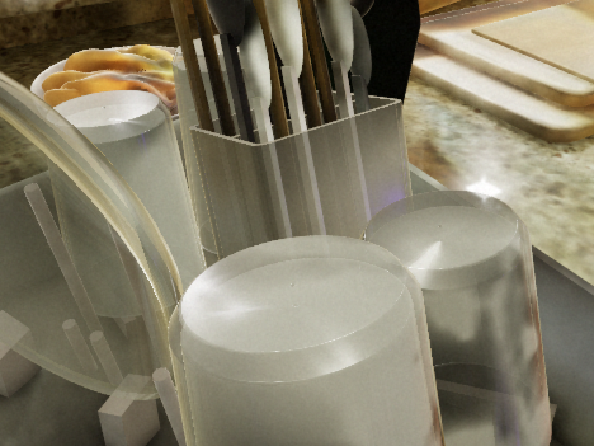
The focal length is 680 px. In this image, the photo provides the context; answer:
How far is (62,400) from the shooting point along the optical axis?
1.082 ft

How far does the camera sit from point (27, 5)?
2.039 feet

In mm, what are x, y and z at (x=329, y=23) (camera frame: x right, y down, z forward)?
(14, -85, 286)

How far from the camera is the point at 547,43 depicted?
27.16 inches

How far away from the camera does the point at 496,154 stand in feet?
1.859

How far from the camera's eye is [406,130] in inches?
23.64

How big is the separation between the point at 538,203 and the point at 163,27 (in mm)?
500

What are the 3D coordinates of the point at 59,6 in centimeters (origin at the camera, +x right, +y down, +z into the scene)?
(-21.7, -19.9, 63.7)

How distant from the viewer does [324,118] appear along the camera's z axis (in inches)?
11.73

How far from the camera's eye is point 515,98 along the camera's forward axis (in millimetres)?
623

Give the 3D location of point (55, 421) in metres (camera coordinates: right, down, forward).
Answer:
(-0.108, 0.089, 0.321)

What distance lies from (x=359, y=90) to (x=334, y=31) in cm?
3.0

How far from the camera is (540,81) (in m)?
0.623

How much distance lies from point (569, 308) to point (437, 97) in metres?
0.400

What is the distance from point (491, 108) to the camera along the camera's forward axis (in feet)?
2.030

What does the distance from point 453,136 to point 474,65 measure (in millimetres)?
129
